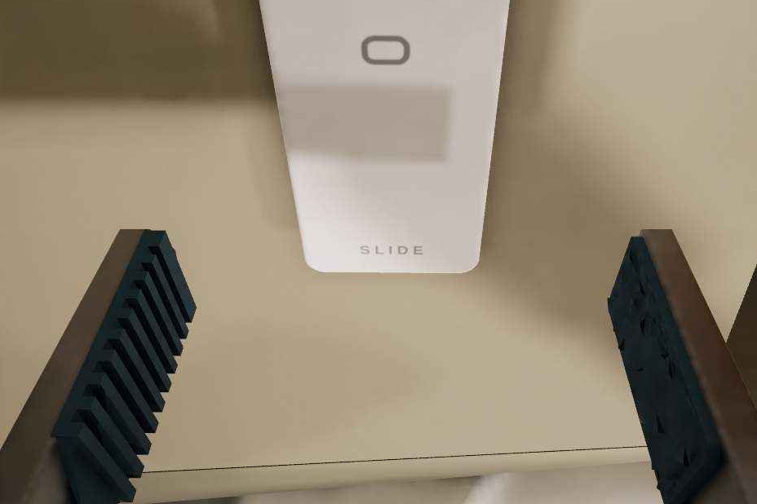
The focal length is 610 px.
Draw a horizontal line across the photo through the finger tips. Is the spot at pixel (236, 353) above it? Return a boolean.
False.

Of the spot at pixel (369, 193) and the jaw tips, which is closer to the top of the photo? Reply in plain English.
The spot at pixel (369, 193) is nearer the top of the photo than the jaw tips.

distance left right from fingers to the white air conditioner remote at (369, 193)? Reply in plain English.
That's 0.010m to the left.

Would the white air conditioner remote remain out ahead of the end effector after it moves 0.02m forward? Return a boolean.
True

